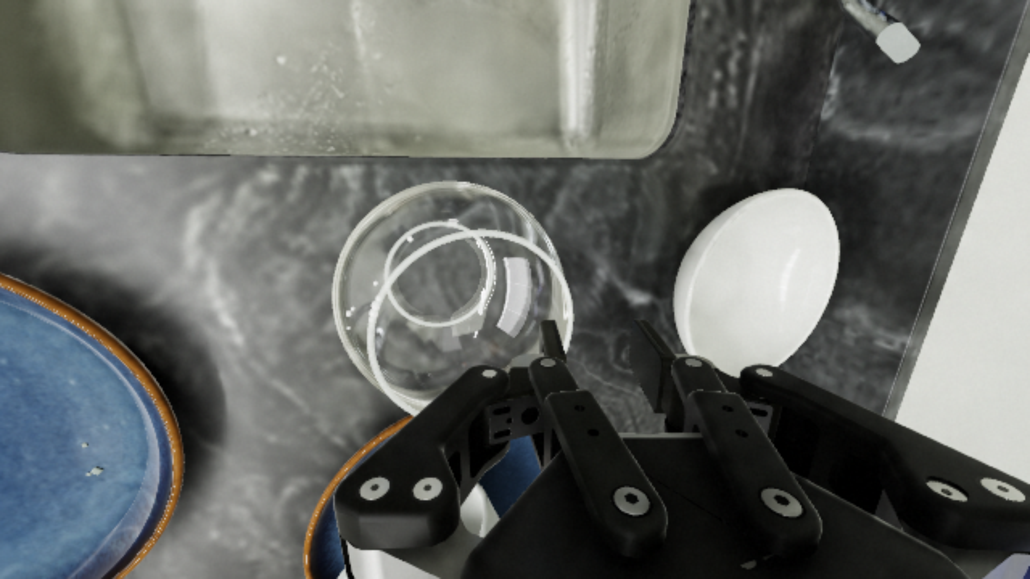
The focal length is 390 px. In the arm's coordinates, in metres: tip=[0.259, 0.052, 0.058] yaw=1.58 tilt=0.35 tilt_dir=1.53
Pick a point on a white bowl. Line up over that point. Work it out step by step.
White bowl: at (763, 275)
Going straight down, the gripper lands at: (568, 321)
Error right in the picture ≈ 0.222 m
Error up in the picture ≈ -0.020 m (as if seen from straight overhead; perspective puts the point's pixel above the landing spot)
Picture right, in the arm's axes = (cos(yaw), sin(yaw)) = (cos(1.58), sin(1.58)) = (-0.009, 1.000)
Picture up, in the arm's axes = (-sin(yaw), cos(yaw)) = (-1.000, -0.009)
Move = error right * picture right + error up * picture up = 0.222 * (-0.009, 1.000) + (-0.020) * (-1.000, -0.009) = (0.018, 0.222) m
New position = tip + move = (0.259, 0.052) + (0.018, 0.222) = (0.277, 0.274) m
Distance to move = sqrt(0.018^2 + 0.222^2) = 0.223 m
Lined up already (within 0.02 m)? 0.223 >= 0.02, so no
